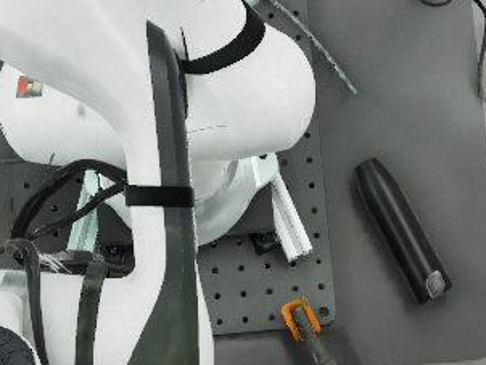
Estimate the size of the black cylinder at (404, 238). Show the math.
Physical size ≈ 15.4 cm
Edges: (363, 162), (437, 297)
Apparent size = √((437 - 363)² + (297 - 162)²) = 154 px
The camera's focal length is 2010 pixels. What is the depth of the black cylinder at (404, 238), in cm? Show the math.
Distance = focal length · physical size / apparent size = 2010 · 15.4 / 154 = 201.0 cm
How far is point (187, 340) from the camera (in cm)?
124.0
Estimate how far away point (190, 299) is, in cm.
125.2
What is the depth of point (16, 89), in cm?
158.1
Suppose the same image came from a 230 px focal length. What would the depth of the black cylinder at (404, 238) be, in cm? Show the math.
Distance = focal length · physical size / apparent size = 230 · 15.4 / 154 = 23.0 cm
